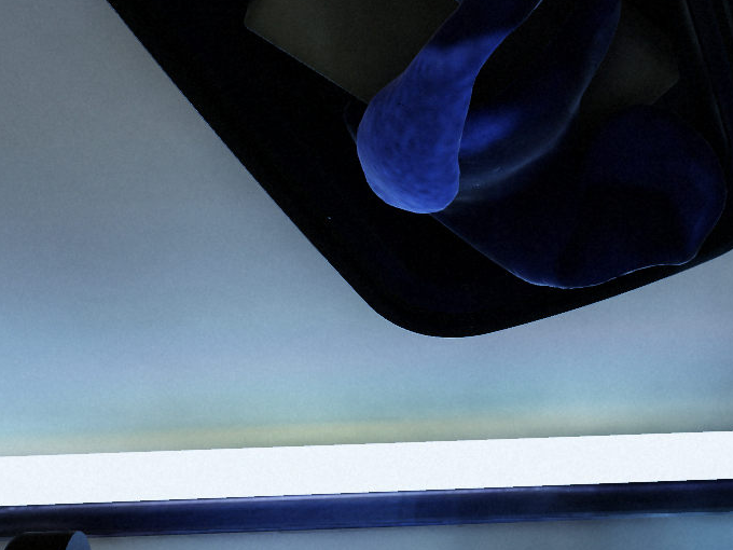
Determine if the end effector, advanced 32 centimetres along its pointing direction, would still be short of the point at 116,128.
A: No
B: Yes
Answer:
A: No
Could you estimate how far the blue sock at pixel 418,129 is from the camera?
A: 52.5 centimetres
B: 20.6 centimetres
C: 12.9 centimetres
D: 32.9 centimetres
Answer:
B: 20.6 centimetres
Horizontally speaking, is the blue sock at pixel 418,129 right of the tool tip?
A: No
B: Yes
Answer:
A: No
